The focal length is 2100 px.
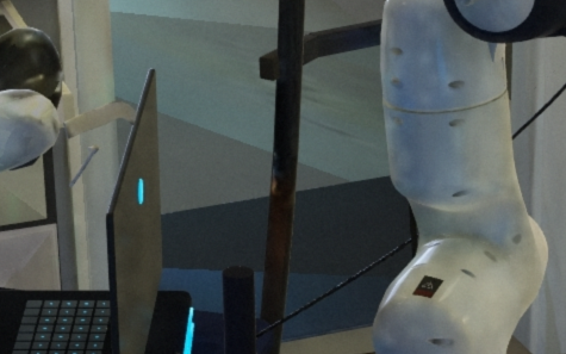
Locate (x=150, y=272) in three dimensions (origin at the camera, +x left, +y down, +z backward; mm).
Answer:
(135, 98, -2143)

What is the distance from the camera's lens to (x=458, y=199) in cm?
183.9

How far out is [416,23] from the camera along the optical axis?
5.867 ft

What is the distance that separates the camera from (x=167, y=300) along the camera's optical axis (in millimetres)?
2256

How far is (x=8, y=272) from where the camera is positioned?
10.013 feet

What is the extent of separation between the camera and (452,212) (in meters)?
1.896

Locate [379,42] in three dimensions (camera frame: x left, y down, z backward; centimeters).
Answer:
(-10.5, -14.6, -228.8)

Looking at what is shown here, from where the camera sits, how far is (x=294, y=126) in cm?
221.3

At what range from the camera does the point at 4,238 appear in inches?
119.23

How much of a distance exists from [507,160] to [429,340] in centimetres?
17.4

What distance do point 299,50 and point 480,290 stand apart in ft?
1.433

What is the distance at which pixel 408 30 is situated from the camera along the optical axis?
1.793 metres

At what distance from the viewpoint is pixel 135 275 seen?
2006mm

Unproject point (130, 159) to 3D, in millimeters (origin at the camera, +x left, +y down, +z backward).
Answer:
(143, -17, -1959)
